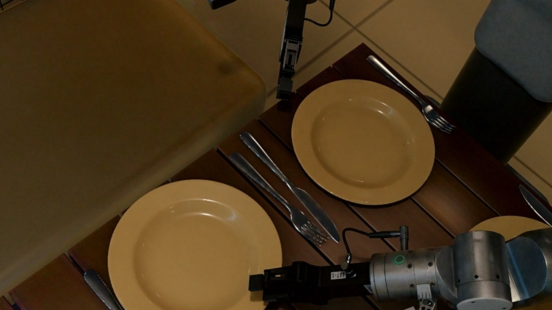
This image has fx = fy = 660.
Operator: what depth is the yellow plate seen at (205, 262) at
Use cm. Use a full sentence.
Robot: In camera coordinates, the yellow plate seen at (205, 262) has a depth of 89.5 cm.
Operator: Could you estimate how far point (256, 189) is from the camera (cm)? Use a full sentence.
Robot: From the viewpoint of this photo, point (256, 189) is 98.2 cm away.
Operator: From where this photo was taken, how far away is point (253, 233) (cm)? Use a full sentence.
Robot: Looking through the camera, point (253, 233) is about 91.3 cm away.
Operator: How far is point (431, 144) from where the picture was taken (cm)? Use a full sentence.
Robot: From the lens, point (431, 144) is about 102.7 cm away.
